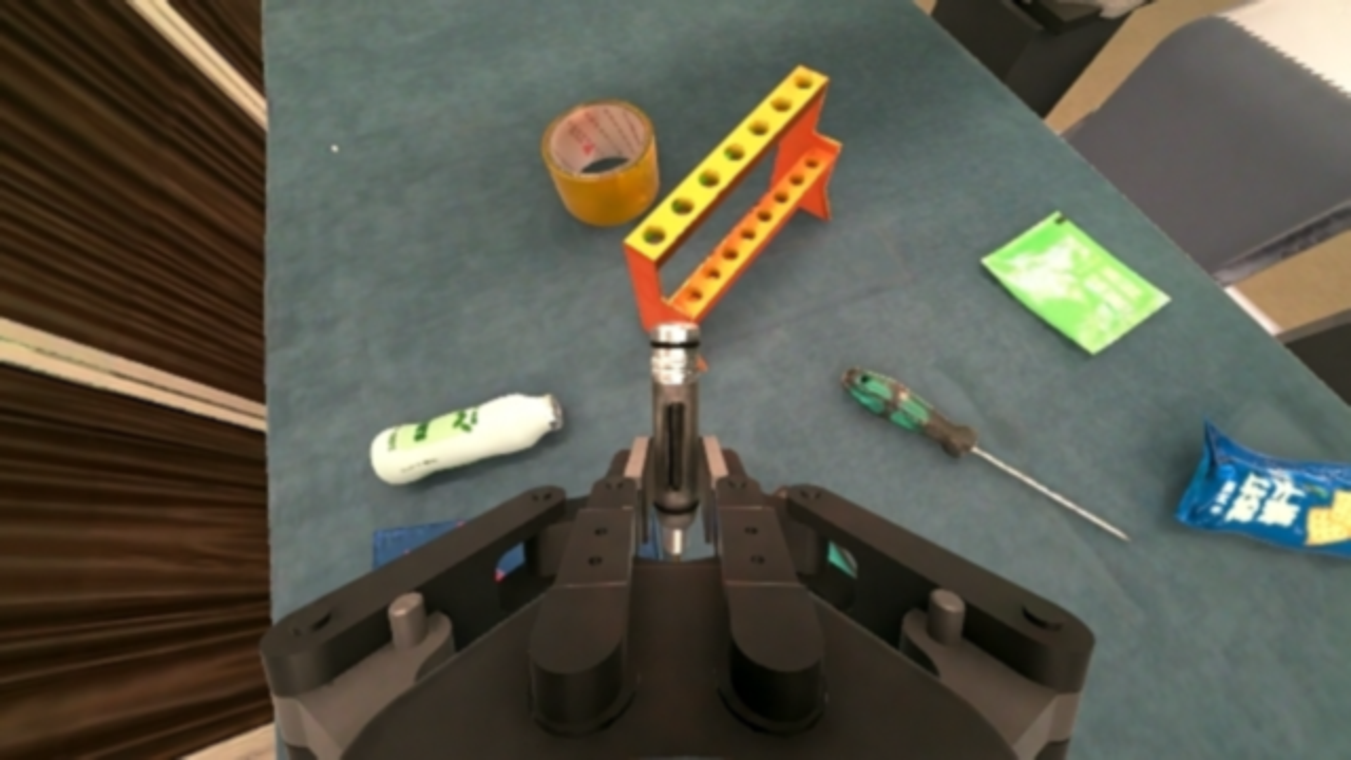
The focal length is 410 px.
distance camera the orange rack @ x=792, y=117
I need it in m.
0.250
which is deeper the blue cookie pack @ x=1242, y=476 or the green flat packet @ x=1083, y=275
green flat packet
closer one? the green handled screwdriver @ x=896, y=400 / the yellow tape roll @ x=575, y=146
green handled screwdriver
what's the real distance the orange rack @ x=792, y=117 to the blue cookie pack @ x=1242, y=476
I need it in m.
0.331
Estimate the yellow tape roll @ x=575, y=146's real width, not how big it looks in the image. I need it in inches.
3.3
